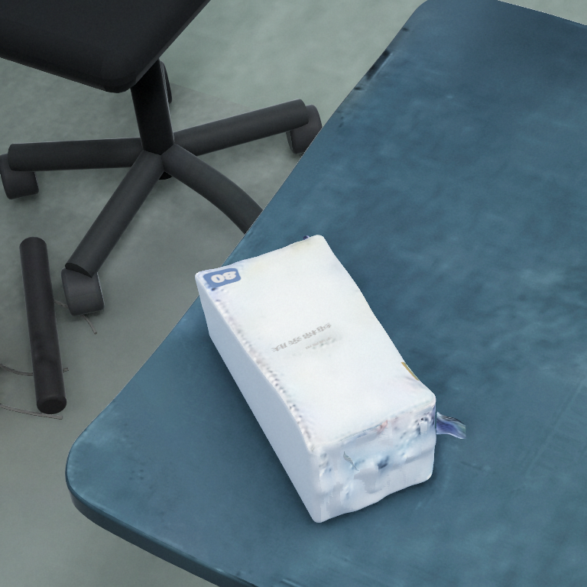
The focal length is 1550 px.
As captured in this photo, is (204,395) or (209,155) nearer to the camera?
(204,395)

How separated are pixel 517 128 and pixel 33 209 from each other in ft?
4.04

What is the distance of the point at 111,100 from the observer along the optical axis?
2707 millimetres

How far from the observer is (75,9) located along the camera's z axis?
2076mm

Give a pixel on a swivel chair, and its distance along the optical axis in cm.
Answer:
[71, 35], 203.9 cm

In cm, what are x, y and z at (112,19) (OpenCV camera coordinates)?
(-24.0, -36.4, 205.6)

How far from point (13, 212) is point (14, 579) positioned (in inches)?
27.68

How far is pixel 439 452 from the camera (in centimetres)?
124.1

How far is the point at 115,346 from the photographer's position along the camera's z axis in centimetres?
232.7

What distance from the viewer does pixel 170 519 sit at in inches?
47.97

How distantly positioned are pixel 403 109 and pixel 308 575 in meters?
0.53

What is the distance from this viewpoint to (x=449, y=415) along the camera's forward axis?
4.151ft

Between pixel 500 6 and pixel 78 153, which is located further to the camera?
pixel 78 153

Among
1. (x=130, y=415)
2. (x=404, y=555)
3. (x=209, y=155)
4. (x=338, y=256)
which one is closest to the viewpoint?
(x=404, y=555)

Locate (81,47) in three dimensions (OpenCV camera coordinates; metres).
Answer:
(-0.278, -0.323, 2.025)

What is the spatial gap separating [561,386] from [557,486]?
0.328 feet

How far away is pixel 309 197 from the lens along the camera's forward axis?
144.7cm

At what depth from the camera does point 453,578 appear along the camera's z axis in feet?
3.82
